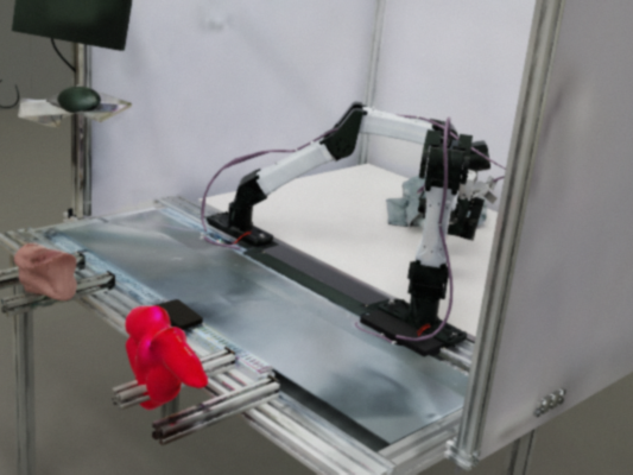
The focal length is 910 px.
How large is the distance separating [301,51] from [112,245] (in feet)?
2.97

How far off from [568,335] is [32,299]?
1.05 m

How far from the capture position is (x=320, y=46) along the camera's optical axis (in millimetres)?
2765

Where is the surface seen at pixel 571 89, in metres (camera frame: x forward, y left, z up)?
(1.412, -0.395, 0.229)

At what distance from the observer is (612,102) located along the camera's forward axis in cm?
151.6

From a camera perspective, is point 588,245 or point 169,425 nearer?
point 169,425

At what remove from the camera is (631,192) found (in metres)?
1.68

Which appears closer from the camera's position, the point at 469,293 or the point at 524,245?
the point at 524,245

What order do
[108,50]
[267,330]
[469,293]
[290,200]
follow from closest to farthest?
[267,330]
[469,293]
[108,50]
[290,200]

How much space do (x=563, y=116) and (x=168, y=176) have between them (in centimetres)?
135.9

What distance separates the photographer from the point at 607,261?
5.610 ft

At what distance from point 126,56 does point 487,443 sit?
4.365 ft

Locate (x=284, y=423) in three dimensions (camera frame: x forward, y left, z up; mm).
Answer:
(1543, 55, -316)

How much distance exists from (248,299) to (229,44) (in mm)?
872

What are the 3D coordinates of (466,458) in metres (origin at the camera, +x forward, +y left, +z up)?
(1.516, -0.249, -0.369)

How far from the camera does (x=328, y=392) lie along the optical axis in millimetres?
1650

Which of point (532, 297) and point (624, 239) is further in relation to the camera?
point (624, 239)

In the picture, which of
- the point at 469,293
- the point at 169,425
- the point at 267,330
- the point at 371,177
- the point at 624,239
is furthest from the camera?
the point at 371,177

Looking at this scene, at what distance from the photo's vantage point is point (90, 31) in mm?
2040

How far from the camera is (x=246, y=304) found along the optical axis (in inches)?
76.78

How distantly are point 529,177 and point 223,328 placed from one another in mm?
754

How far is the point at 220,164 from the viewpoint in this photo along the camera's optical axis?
8.666 ft

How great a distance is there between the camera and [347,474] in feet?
4.68
